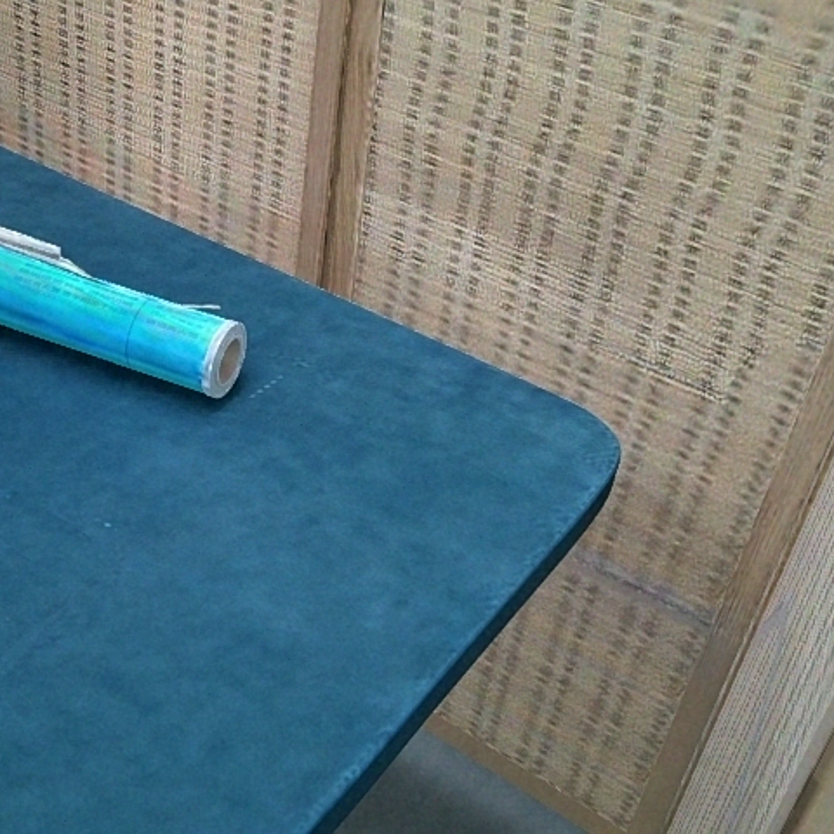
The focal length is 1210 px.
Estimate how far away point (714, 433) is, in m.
1.03
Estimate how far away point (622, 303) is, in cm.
102.8
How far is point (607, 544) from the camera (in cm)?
115.2
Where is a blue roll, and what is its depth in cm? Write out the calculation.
Pixel: (86, 318)
Edges: (12, 328), (41, 241)
Size in the image = sqrt((41 - 12)**2 + (328 - 241)**2) = 92 px
Physical size ~ 5.7 cm
Depth = focal length * physical size / size in the image = 1210 * 5.7 / 92 = 75.0 cm
